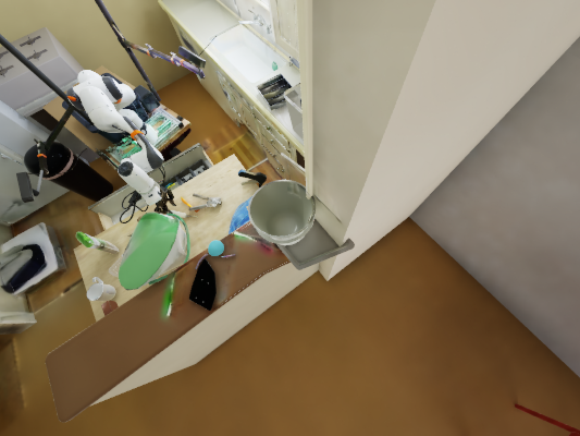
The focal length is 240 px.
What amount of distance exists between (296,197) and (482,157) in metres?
1.074

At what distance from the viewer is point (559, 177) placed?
1.066 m

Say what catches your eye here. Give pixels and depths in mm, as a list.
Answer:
- black bin [88, 185]: 2298 mm
- green white container [152, 250]: 1047 mm
- grey shallow tray [310, 246]: 1072 mm

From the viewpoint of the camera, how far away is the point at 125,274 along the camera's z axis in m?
1.057

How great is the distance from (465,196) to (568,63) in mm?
820

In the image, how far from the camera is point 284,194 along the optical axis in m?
1.038

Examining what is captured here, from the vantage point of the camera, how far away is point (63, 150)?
202.9 centimetres

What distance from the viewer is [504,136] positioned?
1154 millimetres

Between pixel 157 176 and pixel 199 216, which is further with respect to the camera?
pixel 157 176

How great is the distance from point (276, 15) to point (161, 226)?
1182mm

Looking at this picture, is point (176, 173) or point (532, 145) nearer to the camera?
point (532, 145)

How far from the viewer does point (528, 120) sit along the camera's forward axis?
1.039 meters

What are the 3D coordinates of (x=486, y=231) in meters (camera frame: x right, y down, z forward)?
(1.276, 0.090, 1.568)

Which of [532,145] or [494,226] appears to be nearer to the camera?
[532,145]

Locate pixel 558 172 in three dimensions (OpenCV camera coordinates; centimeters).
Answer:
(117.6, -19.7, 106.0)

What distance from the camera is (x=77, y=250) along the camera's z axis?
133.0 cm

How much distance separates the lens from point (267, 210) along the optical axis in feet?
3.465

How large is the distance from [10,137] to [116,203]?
146.5 cm
